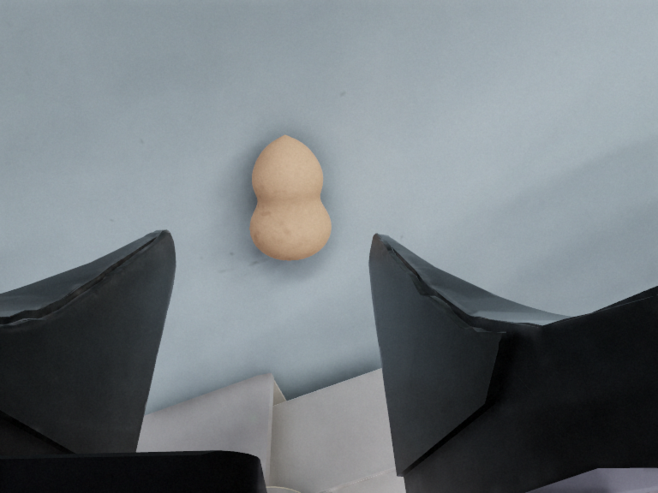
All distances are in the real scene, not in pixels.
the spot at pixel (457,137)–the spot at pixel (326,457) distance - 17.5 centimeters
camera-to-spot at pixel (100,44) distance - 20.0 centimeters
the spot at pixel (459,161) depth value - 23.5 centimeters
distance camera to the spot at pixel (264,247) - 21.2 centimeters
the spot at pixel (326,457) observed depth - 23.6 centimeters
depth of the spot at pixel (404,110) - 22.2 centimeters
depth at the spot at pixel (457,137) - 23.0 centimeters
